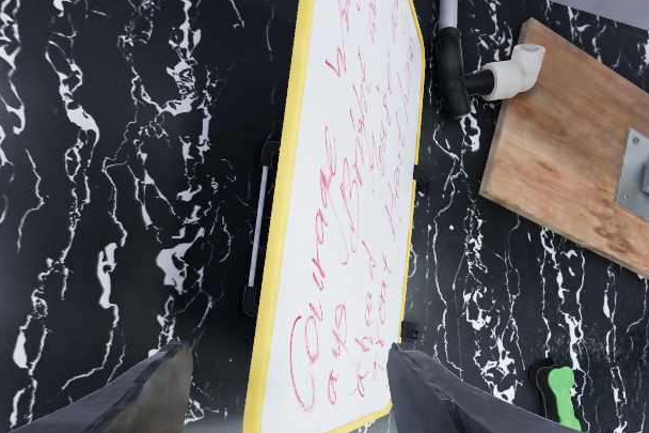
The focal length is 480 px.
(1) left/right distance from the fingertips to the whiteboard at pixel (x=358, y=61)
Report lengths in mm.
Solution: 44 millimetres to the right, approximately.
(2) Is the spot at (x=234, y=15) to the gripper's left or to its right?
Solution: Left, that's it.
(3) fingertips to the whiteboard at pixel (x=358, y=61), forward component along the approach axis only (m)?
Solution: Still 0.203 metres.
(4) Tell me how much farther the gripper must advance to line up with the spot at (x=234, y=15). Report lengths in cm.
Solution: Estimated 39.3 centimetres.
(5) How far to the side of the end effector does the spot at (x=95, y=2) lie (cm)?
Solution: My estimate is 15.7 centimetres to the left.
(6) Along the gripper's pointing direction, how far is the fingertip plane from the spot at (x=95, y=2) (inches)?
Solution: Around 14.2 inches to go.
